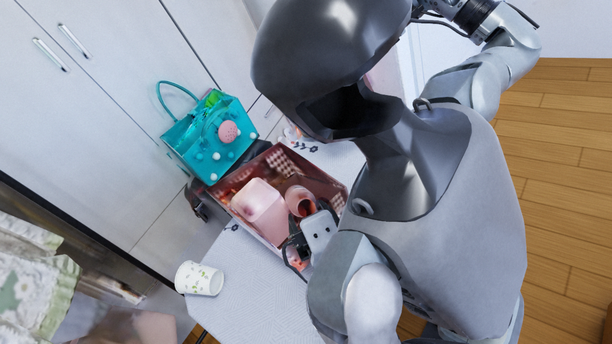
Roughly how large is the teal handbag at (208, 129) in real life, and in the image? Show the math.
Real size ≈ 37.6 cm
Edges: (163, 79), (236, 160)
Apparent size = √((236 − 163)² + (160 − 79)²) = 109 px
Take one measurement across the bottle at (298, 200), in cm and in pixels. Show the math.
Real size ≈ 5.7 cm
Edges: (288, 206), (313, 194)
Apparent size = √((313 − 288)² + (206 − 194)²) = 28 px
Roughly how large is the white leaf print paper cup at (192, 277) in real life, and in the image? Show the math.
Real size ≈ 10.0 cm
Edges: (175, 276), (223, 279)
Apparent size = √((223 − 175)² + (279 − 276)²) = 48 px
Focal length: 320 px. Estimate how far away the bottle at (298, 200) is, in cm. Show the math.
Distance from the camera = focal length × real size / apparent size = 320 × 5.7 / 28 = 65.1 cm
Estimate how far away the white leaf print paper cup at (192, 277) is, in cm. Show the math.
Distance from the camera = focal length × real size / apparent size = 320 × 10.0 / 48 = 66.7 cm
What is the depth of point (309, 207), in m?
0.598
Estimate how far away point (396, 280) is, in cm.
30.1
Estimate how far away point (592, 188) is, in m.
1.311
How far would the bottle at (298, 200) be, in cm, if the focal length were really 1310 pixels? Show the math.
Distance from the camera = focal length × real size / apparent size = 1310 × 5.7 / 28 = 266.7 cm
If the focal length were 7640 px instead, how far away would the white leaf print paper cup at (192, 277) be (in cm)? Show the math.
Distance from the camera = focal length × real size / apparent size = 7640 × 10.0 / 48 = 1591.7 cm
